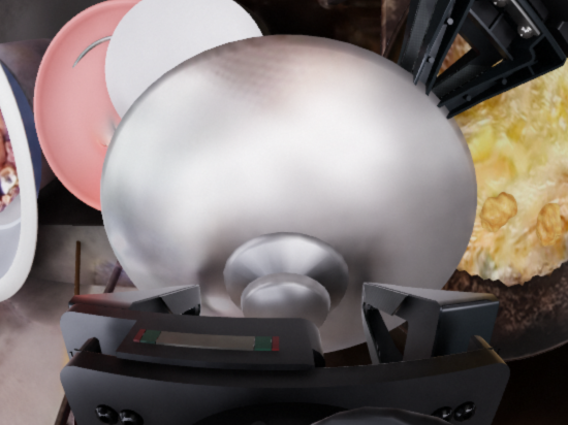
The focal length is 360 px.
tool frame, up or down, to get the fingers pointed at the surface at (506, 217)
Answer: down
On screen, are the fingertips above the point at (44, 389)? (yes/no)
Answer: yes
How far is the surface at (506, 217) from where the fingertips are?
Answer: 42.4 cm
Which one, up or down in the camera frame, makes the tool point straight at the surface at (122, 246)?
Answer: up
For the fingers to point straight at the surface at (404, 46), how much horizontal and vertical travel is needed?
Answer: right: 6.1 cm, then up: 12.3 cm
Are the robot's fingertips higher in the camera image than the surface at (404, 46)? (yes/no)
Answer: no
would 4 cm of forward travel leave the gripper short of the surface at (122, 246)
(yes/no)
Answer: no
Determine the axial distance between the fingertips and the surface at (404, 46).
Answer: 1.8 cm
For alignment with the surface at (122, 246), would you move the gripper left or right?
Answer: left
